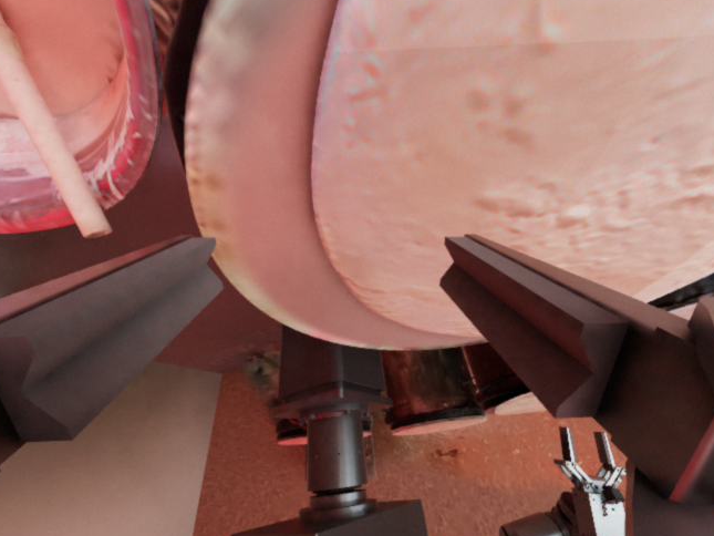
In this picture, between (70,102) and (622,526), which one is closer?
(70,102)

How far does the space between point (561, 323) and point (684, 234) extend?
8.56 inches

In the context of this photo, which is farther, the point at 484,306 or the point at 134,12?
the point at 134,12

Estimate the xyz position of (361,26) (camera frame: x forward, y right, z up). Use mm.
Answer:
(80, 1, 70)

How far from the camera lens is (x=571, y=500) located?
0.74 metres

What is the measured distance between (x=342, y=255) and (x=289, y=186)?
5.1 centimetres

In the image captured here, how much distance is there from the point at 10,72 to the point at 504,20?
0.40m

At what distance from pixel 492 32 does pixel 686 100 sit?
0.09 meters

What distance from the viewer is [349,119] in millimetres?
101

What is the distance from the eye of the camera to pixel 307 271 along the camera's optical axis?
18.5cm

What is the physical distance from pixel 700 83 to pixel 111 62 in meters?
0.47

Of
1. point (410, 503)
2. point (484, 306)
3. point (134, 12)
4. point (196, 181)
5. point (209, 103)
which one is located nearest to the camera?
point (484, 306)

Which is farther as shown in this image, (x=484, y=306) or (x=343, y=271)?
(x=343, y=271)

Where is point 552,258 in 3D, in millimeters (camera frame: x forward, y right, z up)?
(183, 129, 6)

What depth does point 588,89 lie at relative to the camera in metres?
0.10

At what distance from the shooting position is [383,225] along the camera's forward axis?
147mm

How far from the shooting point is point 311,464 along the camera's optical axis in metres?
0.45

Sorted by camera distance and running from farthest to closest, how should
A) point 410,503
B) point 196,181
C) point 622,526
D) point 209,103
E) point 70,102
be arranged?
point 622,526, point 410,503, point 70,102, point 196,181, point 209,103

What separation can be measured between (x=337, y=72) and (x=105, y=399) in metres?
0.10

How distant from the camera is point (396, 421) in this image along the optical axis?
1072 mm

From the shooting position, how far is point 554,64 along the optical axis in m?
0.09

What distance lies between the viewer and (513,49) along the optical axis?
8.7cm

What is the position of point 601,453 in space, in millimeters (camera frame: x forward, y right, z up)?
(639, 560, -425)
